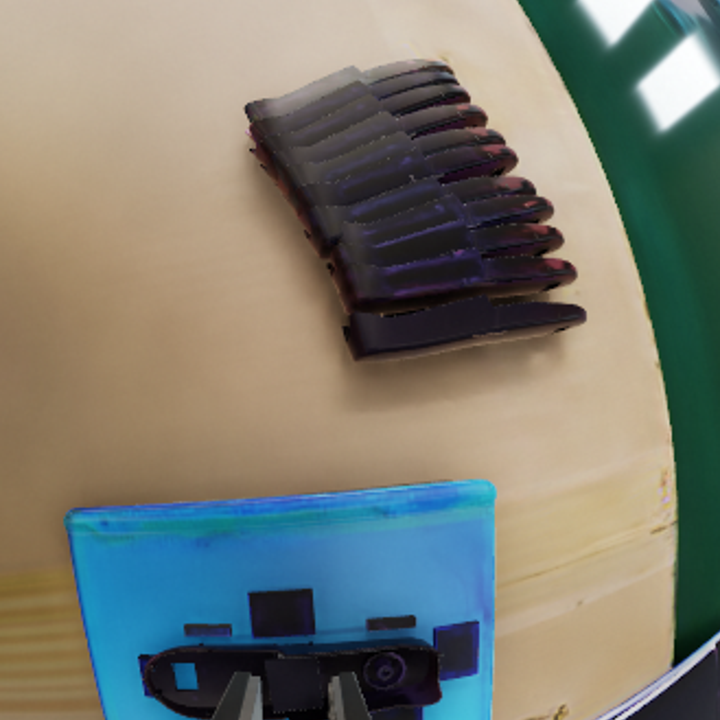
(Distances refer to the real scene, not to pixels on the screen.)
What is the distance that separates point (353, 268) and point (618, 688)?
0.24m

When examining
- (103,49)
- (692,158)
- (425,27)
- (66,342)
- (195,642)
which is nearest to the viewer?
(195,642)

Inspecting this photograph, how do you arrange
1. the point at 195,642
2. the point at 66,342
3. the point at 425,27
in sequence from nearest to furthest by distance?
the point at 195,642 < the point at 66,342 < the point at 425,27

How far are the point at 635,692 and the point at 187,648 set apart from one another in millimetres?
227

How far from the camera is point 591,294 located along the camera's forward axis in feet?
0.70

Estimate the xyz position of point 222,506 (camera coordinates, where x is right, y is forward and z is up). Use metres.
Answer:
(-0.043, 0.143, -0.046)

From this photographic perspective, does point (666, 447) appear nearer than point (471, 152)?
No

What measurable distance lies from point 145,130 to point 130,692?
236mm

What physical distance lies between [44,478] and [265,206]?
0.14 meters

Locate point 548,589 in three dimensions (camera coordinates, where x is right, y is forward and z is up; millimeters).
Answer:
(85, 184, -96)

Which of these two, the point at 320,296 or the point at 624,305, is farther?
the point at 624,305

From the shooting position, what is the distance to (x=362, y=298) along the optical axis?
0.544 feet

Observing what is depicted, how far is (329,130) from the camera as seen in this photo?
0.573 feet

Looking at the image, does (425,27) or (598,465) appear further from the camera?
(425,27)

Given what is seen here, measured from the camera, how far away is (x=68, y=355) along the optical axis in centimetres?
16.5

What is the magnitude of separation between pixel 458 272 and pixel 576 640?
171 millimetres

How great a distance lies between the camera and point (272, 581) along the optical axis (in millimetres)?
145

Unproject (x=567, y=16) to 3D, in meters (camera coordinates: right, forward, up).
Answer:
(0.159, 0.280, 0.261)

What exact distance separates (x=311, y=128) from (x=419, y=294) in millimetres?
77

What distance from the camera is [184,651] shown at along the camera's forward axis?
12.8cm

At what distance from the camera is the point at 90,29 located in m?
0.20

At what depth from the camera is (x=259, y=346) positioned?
180 mm

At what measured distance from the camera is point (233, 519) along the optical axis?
0.14 meters
